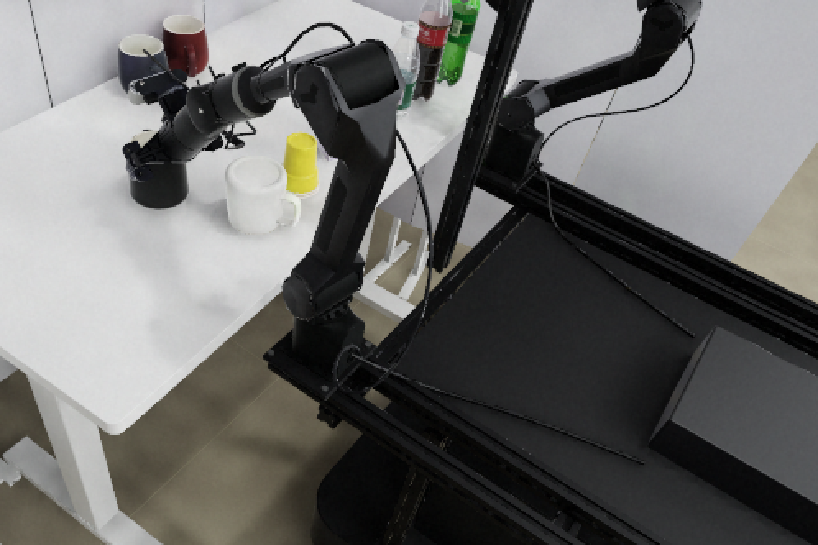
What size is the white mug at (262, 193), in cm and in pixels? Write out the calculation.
Real size: about 11.9 cm
Opposite edges: (262, 156), (262, 234)
Size in the image = 234 - 156 = 78 px
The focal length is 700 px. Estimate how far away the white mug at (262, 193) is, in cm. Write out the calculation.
Depth = focal length * real size / size in the image = 700 * 11.9 / 78 = 106.8 cm
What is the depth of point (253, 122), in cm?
129.7
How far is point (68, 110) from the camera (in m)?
1.254
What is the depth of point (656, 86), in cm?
148.7
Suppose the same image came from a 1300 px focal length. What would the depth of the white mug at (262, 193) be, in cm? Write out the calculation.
Depth = focal length * real size / size in the image = 1300 * 11.9 / 78 = 198.3 cm
